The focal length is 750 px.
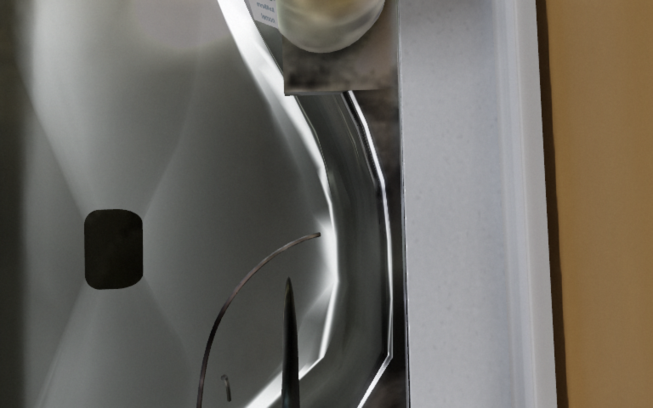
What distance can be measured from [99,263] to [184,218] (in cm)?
53.1

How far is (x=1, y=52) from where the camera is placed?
0.755 meters

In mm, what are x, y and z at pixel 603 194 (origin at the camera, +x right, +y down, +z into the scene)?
(157, -6, 425)

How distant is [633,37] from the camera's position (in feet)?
1.241

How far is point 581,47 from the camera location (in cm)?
45.1

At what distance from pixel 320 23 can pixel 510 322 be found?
0.249 metres

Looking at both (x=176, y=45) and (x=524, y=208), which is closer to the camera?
(x=524, y=208)

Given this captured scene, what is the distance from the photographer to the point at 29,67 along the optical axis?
756 millimetres

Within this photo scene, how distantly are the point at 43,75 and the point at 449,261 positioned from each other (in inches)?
18.35

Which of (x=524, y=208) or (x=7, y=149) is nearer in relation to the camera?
(x=524, y=208)

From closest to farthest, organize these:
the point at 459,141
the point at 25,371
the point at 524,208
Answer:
the point at 524,208, the point at 459,141, the point at 25,371

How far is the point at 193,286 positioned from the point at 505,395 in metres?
0.341

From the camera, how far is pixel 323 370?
0.725m

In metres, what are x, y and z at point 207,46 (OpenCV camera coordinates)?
(-0.121, -0.160, 0.759)

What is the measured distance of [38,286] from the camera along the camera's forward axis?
0.744 m

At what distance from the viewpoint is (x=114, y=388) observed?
2.428 feet

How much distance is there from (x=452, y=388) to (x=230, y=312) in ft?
0.925

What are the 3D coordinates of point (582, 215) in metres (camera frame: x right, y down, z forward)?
(0.157, 0.007, 0.458)

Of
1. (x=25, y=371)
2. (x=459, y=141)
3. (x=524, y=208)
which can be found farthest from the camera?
(x=25, y=371)

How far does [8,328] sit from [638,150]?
614 millimetres

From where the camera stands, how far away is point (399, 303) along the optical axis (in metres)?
0.553

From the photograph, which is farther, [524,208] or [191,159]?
[191,159]

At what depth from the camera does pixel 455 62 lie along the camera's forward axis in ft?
1.797
